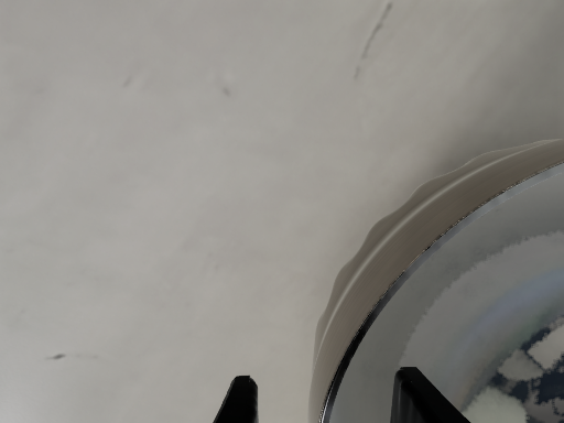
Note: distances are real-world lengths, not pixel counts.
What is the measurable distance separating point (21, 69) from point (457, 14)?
0.142 m

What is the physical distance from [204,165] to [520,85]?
0.380 feet

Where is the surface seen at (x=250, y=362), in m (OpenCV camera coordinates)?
(-0.013, 0.063, 0.157)

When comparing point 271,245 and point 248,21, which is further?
point 271,245

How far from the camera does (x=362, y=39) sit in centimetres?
12.5

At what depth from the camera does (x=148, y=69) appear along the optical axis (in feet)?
0.400

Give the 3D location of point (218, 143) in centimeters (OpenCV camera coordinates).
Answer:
(-2.2, -2.3, 13.0)

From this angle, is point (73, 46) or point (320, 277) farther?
point (320, 277)

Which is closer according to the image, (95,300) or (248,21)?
(248,21)

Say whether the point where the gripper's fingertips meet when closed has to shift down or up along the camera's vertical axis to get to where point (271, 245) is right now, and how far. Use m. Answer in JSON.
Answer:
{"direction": "up", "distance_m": 0.036}

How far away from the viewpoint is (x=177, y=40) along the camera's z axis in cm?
12.0

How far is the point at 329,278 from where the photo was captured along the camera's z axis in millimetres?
149

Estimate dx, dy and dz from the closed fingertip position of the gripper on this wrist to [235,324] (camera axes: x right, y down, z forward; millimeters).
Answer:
(-30, -3, 54)

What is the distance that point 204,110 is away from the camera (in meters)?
0.127

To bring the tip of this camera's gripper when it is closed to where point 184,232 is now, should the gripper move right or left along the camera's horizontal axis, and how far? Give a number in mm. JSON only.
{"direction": "left", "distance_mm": 47}

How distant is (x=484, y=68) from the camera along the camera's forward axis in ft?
0.432

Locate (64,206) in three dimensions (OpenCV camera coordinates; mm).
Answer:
(-76, -2, 132)

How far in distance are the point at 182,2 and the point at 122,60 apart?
2.6 centimetres

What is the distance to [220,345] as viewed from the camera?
153 mm

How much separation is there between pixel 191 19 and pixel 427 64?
80 millimetres

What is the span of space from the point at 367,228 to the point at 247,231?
0.150ft

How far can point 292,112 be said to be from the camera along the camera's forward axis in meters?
0.130

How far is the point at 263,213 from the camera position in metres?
0.139

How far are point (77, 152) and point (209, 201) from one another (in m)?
0.046

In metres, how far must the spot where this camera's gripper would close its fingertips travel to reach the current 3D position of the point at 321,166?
0.076
